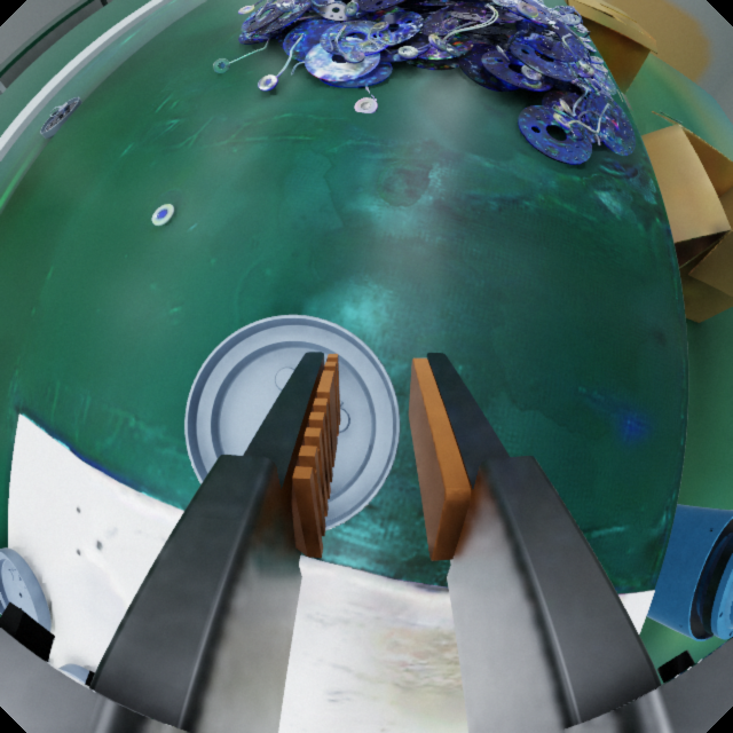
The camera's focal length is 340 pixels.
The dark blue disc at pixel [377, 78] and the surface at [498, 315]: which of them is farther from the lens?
the dark blue disc at pixel [377, 78]
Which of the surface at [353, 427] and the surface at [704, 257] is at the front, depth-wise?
the surface at [353, 427]
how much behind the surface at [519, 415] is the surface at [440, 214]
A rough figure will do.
2 centimeters
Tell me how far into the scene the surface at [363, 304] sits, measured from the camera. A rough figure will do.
14 centimeters
